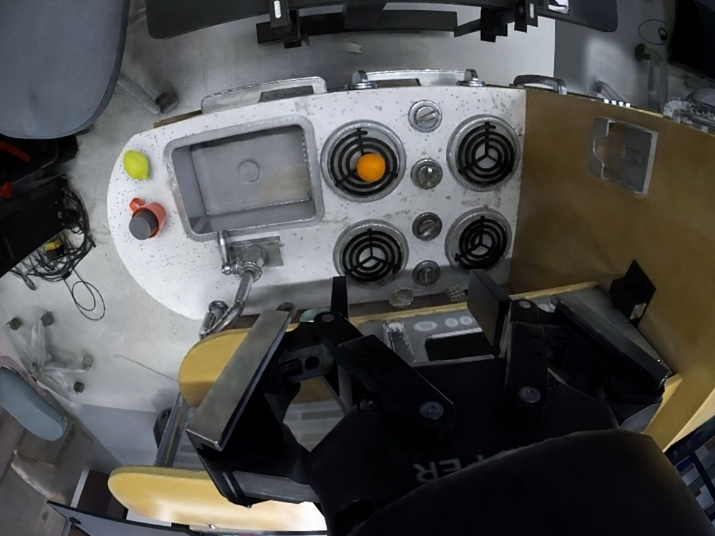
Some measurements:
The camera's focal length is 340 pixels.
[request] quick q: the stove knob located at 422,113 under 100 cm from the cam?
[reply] yes
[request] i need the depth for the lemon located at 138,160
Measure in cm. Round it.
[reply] 45 cm
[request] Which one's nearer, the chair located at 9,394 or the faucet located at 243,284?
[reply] the faucet
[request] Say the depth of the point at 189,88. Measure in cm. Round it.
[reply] 89 cm
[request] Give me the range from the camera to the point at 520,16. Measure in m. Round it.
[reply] 0.27 m
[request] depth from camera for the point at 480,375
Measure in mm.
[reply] 89 mm
